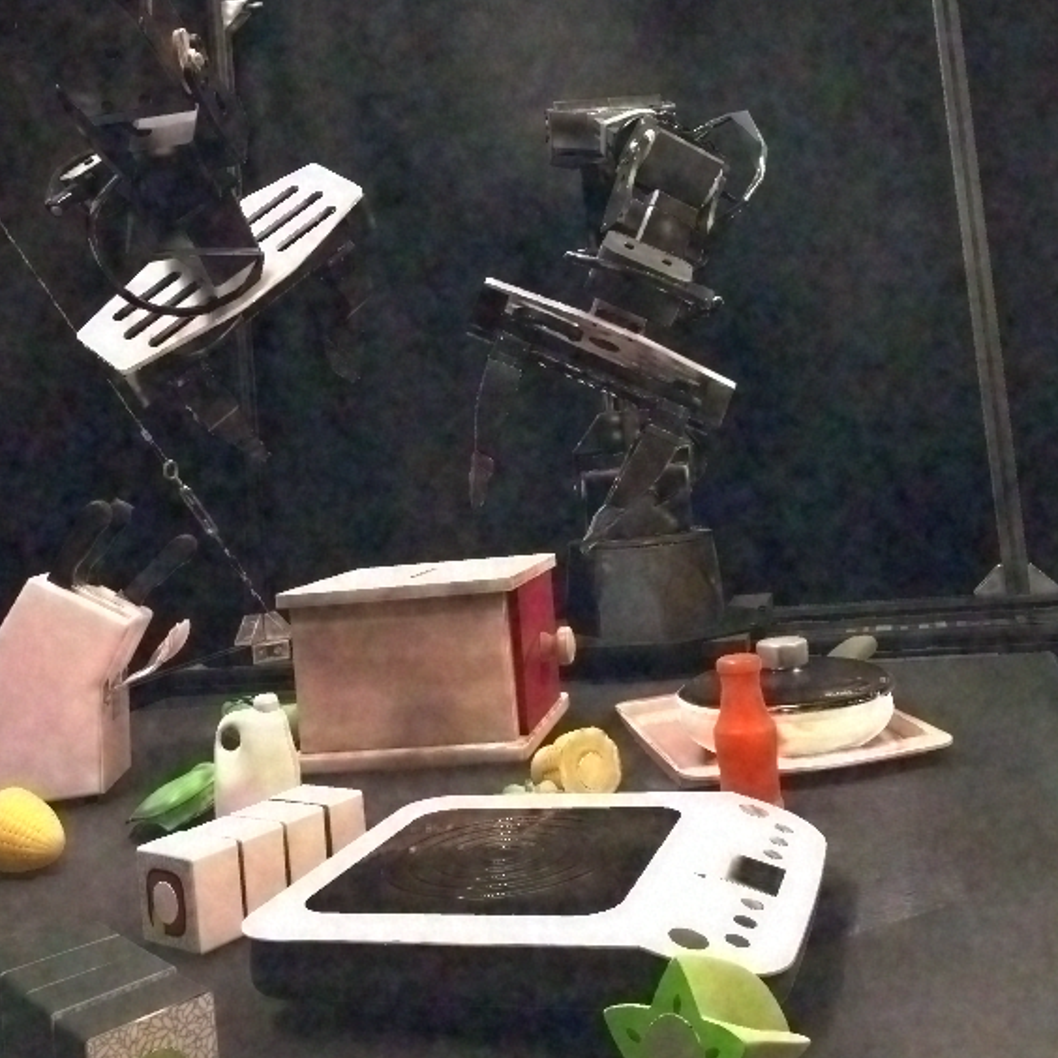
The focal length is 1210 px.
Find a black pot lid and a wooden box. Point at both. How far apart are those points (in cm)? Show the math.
Black pot lid: pixel (846, 687), depth ≈ 63.1 cm
Wooden box: pixel (430, 634), depth ≈ 72.8 cm
Offset across the image ≈ 23.0 cm
Depth offset = 72.8 − 63.1 = 9.7 cm
Straight-line distance = √(offset across the image² + depth offset²) = √(23.0² + 9.7²) = 25.0 cm
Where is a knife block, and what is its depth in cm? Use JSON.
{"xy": [79, 743], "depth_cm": 70.7}
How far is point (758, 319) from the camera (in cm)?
119.1
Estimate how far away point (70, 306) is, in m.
1.03
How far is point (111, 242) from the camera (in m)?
1.10
